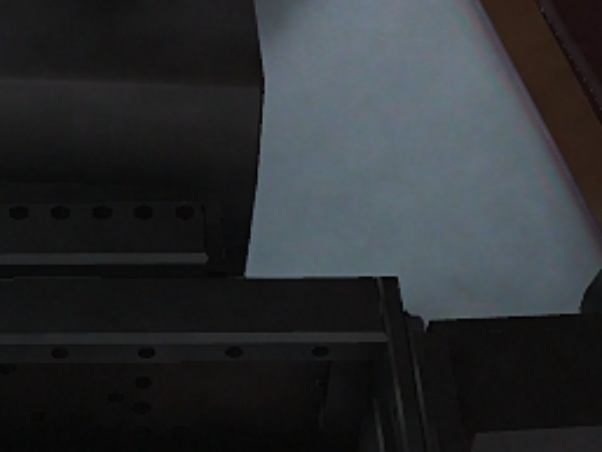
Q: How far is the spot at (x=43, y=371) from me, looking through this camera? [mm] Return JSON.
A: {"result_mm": 255}
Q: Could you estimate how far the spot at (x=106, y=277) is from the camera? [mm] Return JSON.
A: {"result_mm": 245}
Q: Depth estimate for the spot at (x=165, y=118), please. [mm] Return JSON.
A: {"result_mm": 254}
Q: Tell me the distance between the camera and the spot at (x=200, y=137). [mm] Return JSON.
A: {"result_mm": 256}
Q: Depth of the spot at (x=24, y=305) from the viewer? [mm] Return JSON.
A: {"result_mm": 239}
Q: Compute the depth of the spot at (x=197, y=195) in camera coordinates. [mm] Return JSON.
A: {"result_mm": 258}
